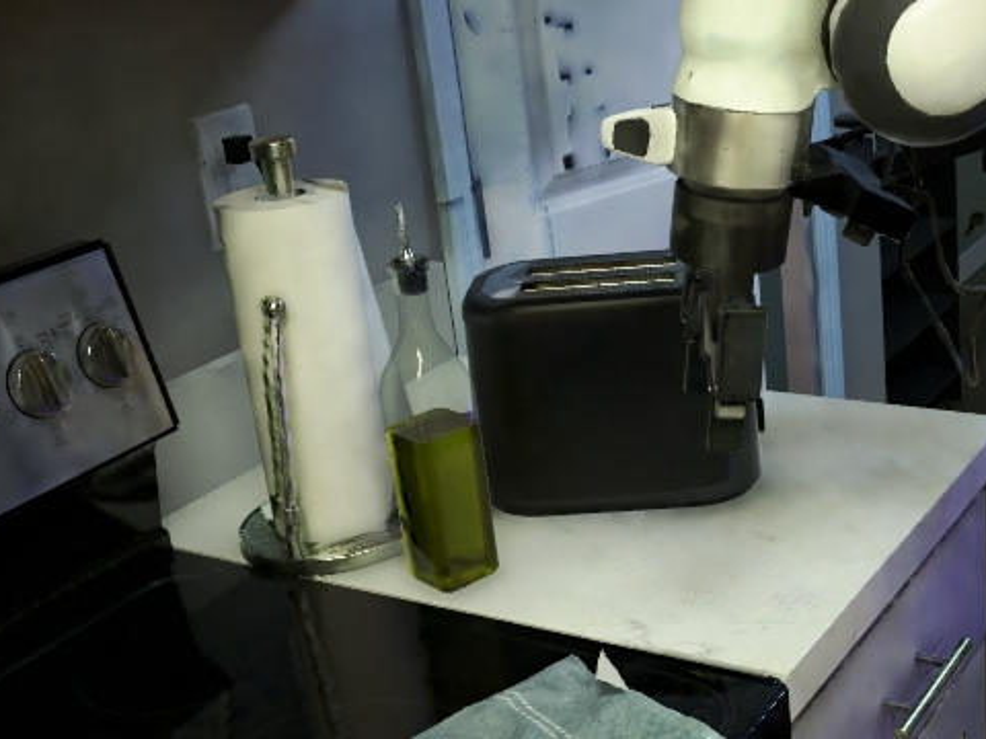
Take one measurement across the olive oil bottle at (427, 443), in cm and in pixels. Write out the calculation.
Real size ≈ 7.2 cm
Edges: (388, 450), (480, 435)
Apparent size = √((480 - 388)² + (450 - 435)²) = 93 px
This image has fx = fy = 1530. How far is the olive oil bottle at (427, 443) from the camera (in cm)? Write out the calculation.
Depth = focal length · real size / apparent size = 1530 · 7.2 / 93 = 118.5 cm
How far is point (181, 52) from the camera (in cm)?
138.1
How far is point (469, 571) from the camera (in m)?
1.193
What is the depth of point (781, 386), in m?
2.714
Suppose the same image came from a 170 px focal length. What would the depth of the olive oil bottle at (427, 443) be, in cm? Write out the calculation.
Depth = focal length · real size / apparent size = 170 · 7.2 / 93 = 13.2 cm
